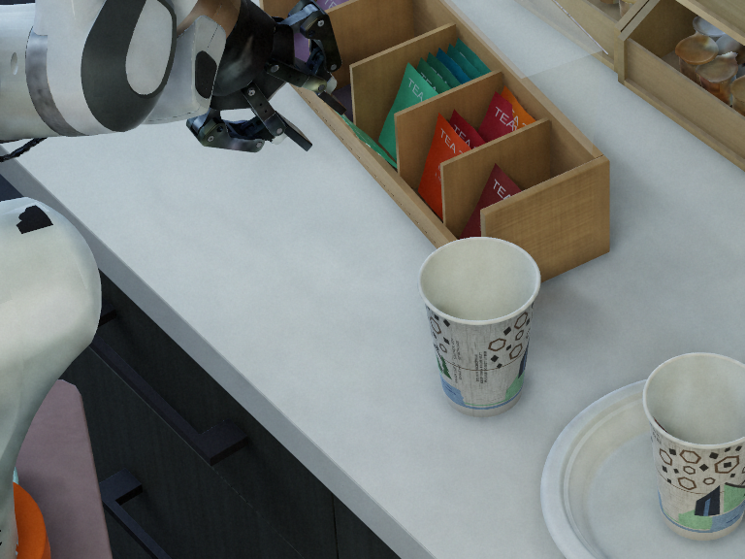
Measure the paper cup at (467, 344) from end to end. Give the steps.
Physical span ≈ 13.3 cm
Edges: (456, 411), (486, 236)
Span in pixels = √((486 − 456)² + (411 − 236)²) = 178 px
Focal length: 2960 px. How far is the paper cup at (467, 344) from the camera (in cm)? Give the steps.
Distance = focal length × physical span / span in pixels = 2960 × 13.3 / 178 = 221.2 cm
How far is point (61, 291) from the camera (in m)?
1.64
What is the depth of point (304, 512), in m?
2.32
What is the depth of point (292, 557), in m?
2.38
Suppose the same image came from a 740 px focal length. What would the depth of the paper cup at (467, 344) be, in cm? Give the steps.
Distance = focal length × physical span / span in pixels = 740 × 13.3 / 178 = 55.3 cm
